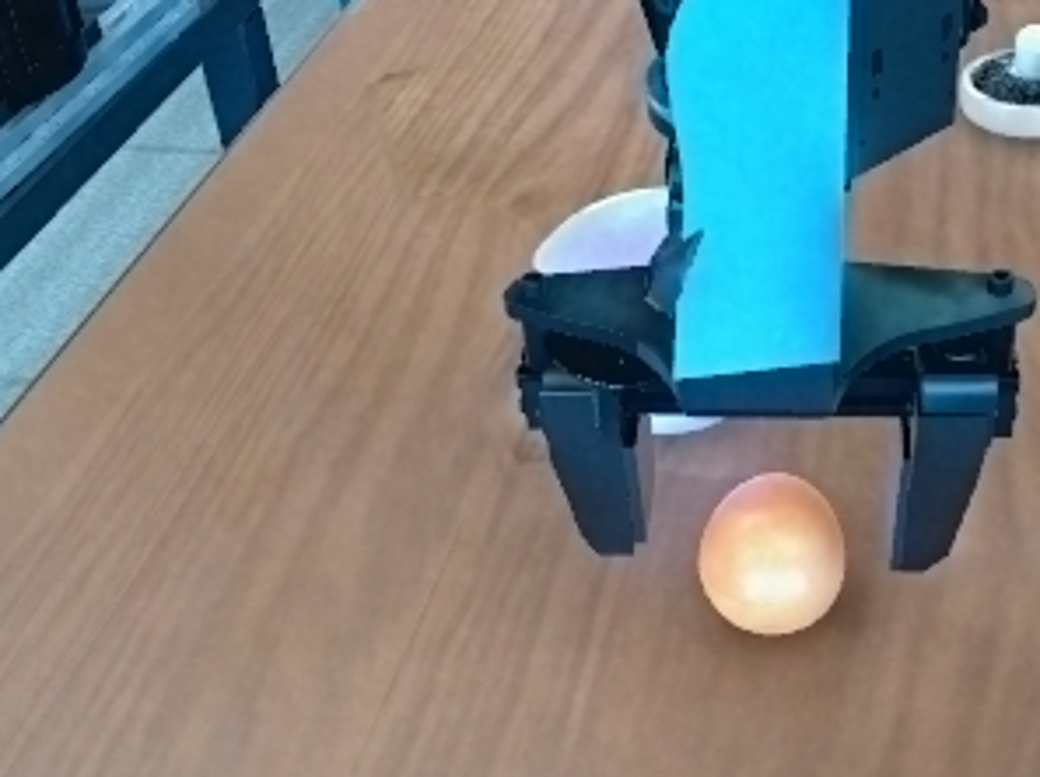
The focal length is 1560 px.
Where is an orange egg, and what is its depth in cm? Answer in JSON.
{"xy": [758, 533], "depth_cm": 32.3}
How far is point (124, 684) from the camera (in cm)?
34.4
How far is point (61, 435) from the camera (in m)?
0.417
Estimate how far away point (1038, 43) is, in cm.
50.1
